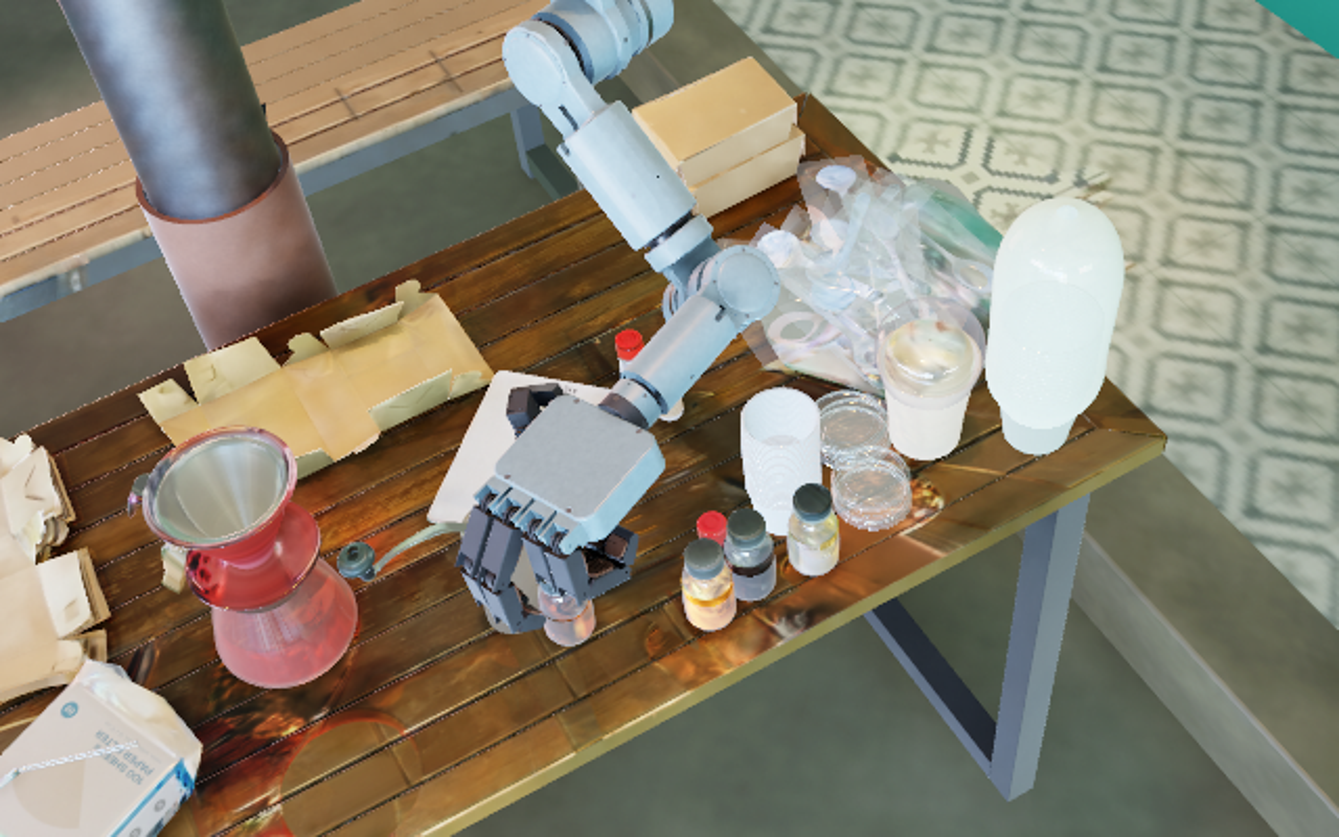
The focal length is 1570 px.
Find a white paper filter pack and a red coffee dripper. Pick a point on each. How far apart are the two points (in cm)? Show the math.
White paper filter pack: pixel (149, 794), depth ≈ 123.5 cm
Red coffee dripper: pixel (243, 568), depth ≈ 124.9 cm
Difference across the image ≈ 19.0 cm
Depth difference = 124.9 - 123.5 = 1.4 cm
Total distance = sqrt(difference across the image^2 + depth difference^2) = sqrt(19.0^2 + 1.4^2) = 19.1 cm
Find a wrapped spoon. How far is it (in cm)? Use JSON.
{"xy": [777, 250], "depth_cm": 158.2}
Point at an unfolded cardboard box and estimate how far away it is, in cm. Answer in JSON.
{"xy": [409, 375], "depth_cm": 154.6}
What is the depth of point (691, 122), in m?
1.60
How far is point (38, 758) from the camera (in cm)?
126.3
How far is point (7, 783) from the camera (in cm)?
125.1
